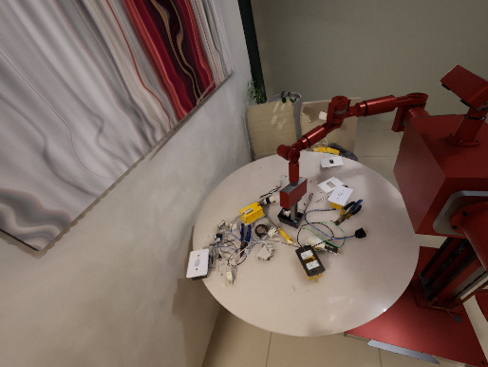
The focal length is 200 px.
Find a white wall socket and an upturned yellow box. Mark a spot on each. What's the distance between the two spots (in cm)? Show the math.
White wall socket: pixel (340, 197), depth ≈ 93.8 cm
Upturned yellow box: pixel (253, 211), depth ≈ 97.4 cm
Difference in the image plane ≈ 42.4 cm
Depth difference = 97.4 - 93.8 = 3.6 cm
Straight-line distance = sqrt(difference in the image plane^2 + depth difference^2) = sqrt(42.4^2 + 3.6^2) = 42.6 cm
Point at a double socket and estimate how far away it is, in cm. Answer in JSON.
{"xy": [311, 263], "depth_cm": 73.5}
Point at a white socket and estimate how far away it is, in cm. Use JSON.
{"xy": [200, 260], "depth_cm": 84.7}
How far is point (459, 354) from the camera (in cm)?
87.1
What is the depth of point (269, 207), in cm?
106.0
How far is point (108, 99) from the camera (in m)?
0.663
